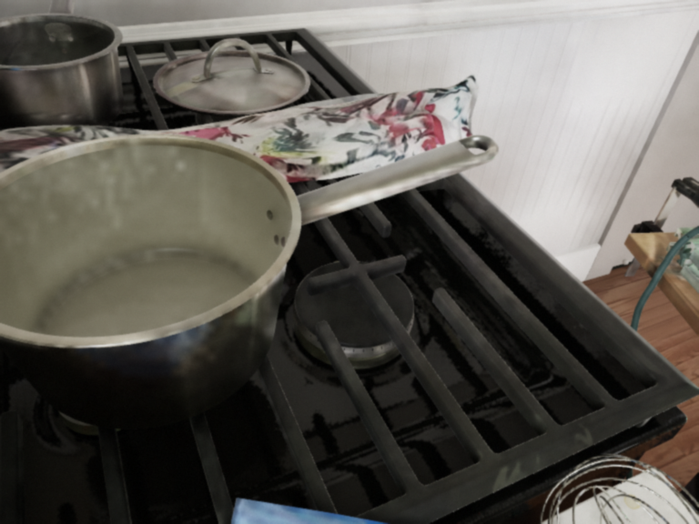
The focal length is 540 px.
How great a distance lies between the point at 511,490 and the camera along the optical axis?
13.71 inches

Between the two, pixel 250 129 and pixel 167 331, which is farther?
pixel 250 129

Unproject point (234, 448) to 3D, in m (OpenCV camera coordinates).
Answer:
(-0.082, 0.133, 0.387)

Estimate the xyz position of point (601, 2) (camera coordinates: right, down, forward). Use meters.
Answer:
(0.540, -0.558, 1.165)

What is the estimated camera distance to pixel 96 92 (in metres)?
0.553

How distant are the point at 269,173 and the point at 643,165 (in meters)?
1.573

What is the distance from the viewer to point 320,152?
1.807 feet

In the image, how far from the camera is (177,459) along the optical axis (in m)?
0.377

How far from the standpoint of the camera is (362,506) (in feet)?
1.095

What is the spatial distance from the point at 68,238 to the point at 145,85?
1.165 feet

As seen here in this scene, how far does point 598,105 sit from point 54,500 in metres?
1.445

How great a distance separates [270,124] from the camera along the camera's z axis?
57.9cm

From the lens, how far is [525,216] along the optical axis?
1565 mm

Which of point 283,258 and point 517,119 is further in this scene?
point 517,119

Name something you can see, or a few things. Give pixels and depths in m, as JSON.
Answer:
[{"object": "black stove grate", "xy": [665, 392], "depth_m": 0.371}, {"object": "pot", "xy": [156, 261], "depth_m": 0.421}, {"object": "steel whisk", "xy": [626, 458], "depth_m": 0.292}]

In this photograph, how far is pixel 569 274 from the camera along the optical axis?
1.513 feet

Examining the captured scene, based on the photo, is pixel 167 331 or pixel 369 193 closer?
pixel 167 331

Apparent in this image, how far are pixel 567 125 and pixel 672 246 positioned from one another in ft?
2.379
